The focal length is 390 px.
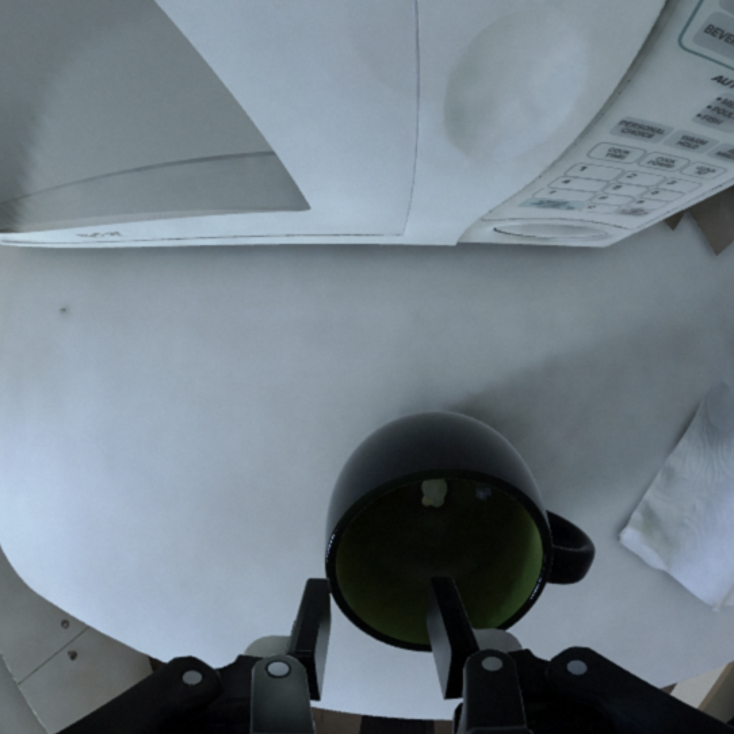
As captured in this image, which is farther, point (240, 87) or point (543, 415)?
point (543, 415)

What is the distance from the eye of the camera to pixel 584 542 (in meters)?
0.16

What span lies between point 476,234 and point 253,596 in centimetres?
29.8

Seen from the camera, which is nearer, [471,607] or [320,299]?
[471,607]

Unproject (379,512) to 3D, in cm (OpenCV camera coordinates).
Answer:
(0.8, 8.9, 22.6)

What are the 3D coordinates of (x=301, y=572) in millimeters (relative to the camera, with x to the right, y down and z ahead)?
(-48, 150, 254)

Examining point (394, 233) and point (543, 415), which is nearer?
point (394, 233)

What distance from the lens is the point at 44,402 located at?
10.87 inches

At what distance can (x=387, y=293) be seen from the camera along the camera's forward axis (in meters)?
0.23

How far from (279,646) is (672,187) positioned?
19.1cm

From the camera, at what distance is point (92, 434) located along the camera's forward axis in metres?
0.27

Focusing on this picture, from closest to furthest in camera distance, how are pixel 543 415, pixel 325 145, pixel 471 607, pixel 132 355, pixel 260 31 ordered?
1. pixel 260 31
2. pixel 325 145
3. pixel 471 607
4. pixel 543 415
5. pixel 132 355

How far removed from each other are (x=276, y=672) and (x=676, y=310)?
0.980ft

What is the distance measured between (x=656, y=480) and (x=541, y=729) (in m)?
0.23

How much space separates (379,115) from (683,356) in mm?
265

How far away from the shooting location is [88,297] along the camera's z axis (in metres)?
0.26

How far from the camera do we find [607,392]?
22.3 cm

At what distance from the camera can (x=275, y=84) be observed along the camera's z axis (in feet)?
0.22

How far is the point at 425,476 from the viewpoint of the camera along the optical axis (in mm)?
128

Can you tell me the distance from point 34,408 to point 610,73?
44.6cm

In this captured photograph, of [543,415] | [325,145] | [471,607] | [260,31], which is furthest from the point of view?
[543,415]

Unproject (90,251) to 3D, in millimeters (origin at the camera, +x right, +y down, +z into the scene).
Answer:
(-235, -95, 260)

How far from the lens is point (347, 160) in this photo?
107 millimetres
